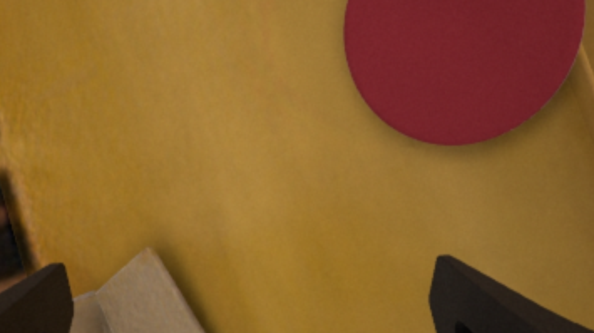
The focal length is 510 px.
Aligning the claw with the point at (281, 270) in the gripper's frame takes 1.3 cm right and 9.8 cm down.
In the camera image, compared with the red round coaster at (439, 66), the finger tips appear lower.
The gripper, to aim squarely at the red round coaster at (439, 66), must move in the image up.
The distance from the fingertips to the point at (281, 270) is 15.4 cm.
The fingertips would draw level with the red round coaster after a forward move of 9.3 cm.
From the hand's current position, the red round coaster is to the right.
